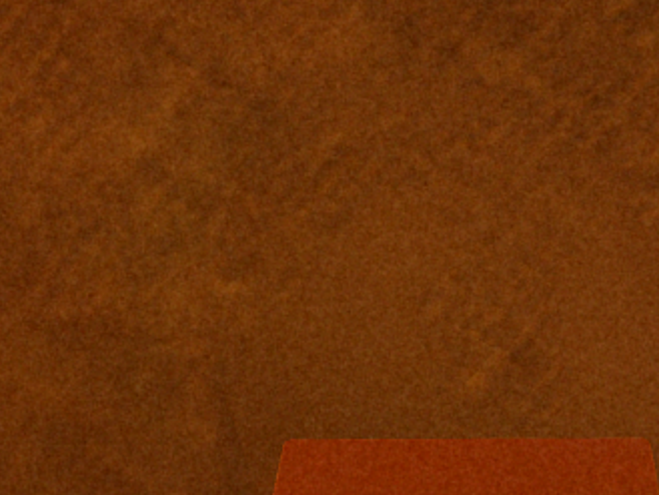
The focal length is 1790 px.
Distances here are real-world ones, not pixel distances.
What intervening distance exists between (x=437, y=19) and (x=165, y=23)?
0.030 m

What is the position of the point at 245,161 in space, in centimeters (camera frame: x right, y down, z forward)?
(-1.0, -1.0, 20.8)

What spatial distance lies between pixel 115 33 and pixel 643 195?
0.206 ft

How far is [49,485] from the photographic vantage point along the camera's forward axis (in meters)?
0.242

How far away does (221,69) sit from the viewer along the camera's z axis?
20.1cm

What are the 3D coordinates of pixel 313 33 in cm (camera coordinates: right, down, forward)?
(-0.2, -2.4, 19.8)

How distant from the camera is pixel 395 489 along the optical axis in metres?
0.116

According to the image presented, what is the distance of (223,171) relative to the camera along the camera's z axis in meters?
0.209

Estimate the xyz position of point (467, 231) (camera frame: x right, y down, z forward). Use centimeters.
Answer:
(1.6, -0.2, 21.1)

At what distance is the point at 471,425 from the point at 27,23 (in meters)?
0.075

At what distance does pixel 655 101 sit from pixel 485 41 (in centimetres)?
2.1

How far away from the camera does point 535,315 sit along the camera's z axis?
0.712 feet

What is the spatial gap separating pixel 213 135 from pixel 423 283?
0.031 metres

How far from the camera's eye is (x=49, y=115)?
0.678 ft

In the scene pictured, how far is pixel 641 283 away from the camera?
213mm

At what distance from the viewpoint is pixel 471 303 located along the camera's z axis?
0.217 metres

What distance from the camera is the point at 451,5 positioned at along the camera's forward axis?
0.194 m
